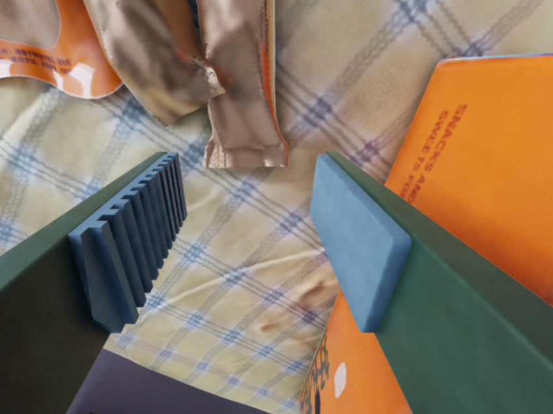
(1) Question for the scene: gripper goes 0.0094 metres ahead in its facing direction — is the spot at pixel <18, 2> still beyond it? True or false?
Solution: True.
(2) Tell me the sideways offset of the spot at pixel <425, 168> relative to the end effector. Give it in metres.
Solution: Right: 0.063 metres.
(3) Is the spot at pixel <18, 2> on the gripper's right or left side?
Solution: Left.
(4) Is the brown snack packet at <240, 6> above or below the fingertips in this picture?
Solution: Above.
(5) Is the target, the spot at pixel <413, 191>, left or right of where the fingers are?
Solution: Right.
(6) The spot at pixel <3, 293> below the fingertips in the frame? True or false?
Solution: True.
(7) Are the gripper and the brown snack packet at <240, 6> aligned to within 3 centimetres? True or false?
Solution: False.
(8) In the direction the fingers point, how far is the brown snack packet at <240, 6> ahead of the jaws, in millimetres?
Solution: 8 millimetres.
